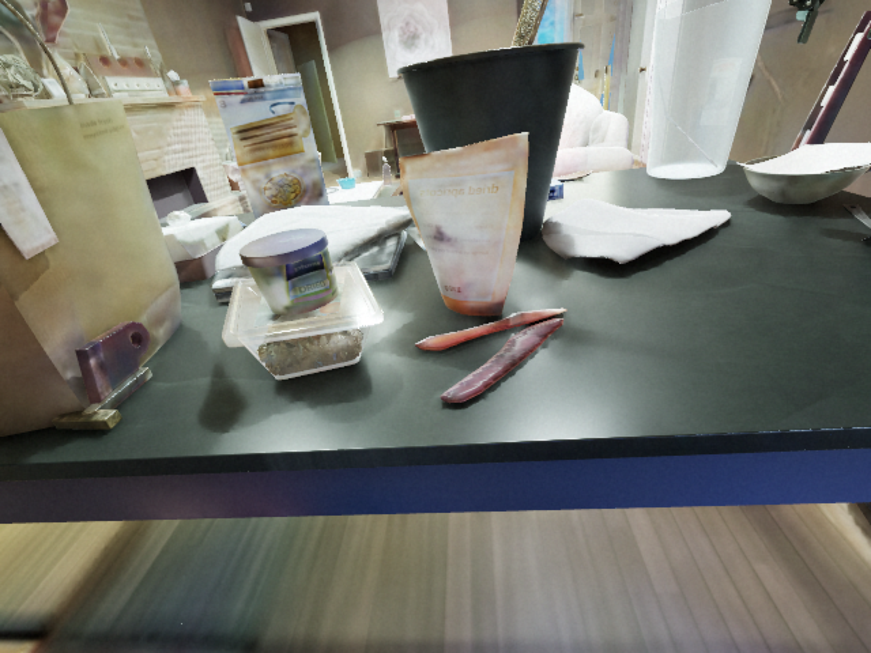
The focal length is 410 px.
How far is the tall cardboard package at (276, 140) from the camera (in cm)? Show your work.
Physical size ≈ 18.4 cm
Edge pixels: (232, 151), (313, 132)
Apparent size = √((313 - 232)² + (151 - 132)²) = 83 px
Distance = focal length × physical size / apparent size = 410 × 18.4 / 83 = 90.9 cm
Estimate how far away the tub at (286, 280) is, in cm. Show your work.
Physical size ≈ 7.5 cm
Edge pixels: (261, 293), (335, 274)
Apparent size = √((335 - 261)² + (293 - 274)²) = 76 px
Distance = focal length × physical size / apparent size = 410 × 7.5 / 76 = 40.5 cm
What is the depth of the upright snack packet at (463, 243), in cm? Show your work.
Physical size ≈ 18.7 cm
Edge pixels: (463, 146), (463, 314)
Apparent size = 314 - 146 = 168 px
Distance = focal length × physical size / apparent size = 410 × 18.7 / 168 = 45.6 cm
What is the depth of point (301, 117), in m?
0.93
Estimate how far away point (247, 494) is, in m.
0.40
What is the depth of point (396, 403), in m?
0.37
